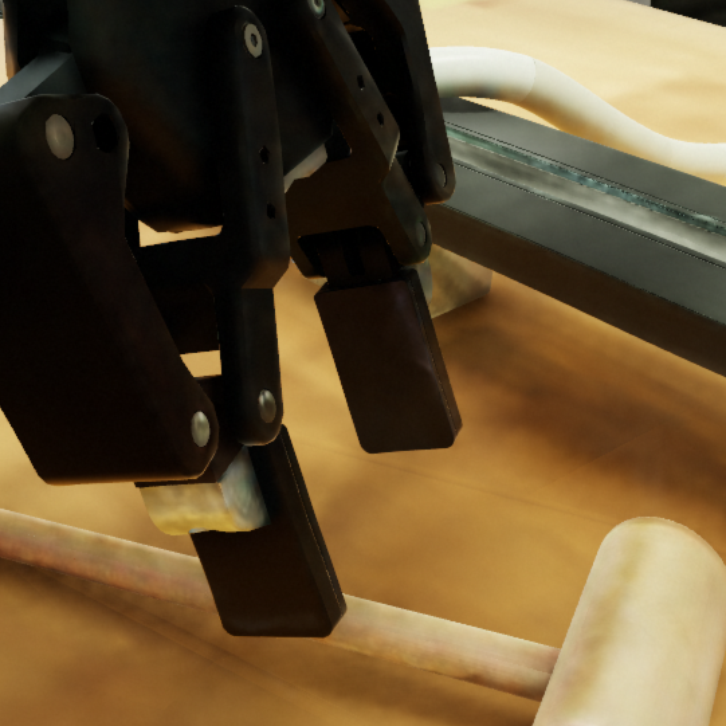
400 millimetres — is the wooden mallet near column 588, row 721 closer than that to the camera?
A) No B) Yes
B
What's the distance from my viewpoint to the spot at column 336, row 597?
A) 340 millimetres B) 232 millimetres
B
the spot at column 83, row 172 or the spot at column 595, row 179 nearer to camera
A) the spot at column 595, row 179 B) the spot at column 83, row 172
B
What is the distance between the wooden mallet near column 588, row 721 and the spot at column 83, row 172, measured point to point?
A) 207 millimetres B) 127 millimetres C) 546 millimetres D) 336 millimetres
B
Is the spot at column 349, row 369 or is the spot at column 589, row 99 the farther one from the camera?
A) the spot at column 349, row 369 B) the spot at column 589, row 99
B
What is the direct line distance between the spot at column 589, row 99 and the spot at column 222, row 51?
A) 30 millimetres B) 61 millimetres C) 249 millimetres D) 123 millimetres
C
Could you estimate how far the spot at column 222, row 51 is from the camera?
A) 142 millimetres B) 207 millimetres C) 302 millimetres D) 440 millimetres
B
